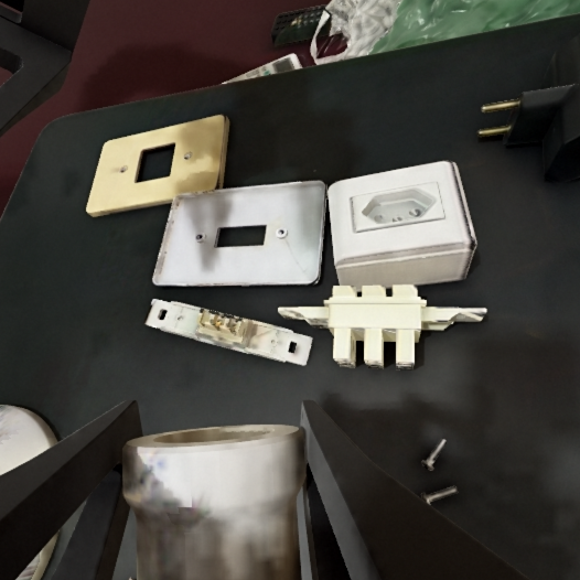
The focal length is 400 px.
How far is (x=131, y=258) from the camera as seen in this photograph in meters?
0.30

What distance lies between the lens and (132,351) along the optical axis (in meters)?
0.27

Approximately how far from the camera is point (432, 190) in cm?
21.5

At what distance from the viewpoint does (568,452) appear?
0.19 meters

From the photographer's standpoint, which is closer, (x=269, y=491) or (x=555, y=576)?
(x=269, y=491)

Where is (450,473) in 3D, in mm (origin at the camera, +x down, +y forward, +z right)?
(88, 196, 75)

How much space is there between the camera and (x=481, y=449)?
197 mm

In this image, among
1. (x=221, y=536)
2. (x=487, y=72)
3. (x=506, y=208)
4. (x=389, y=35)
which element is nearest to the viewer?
(x=221, y=536)

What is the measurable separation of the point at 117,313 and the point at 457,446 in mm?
230

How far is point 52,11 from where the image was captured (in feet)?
0.50

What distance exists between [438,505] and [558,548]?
47 millimetres

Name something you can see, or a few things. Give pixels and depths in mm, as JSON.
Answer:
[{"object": "white surface socket box", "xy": [390, 248], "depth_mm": 207}, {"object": "beige lamp socket", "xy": [244, 548], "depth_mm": 71}, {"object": "white cover plate", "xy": [291, 265], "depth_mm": 263}, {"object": "cream cover plate", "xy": [191, 172], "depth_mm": 318}, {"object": "cream switch module", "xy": [355, 320], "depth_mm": 206}]

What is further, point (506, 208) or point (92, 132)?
point (92, 132)

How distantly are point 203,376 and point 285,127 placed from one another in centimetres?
20.5

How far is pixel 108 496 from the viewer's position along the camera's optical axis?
0.08 m

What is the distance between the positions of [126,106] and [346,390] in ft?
1.15

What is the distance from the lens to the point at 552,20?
30.4cm

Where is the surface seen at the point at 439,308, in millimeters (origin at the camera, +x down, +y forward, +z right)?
(9, 204, 72)
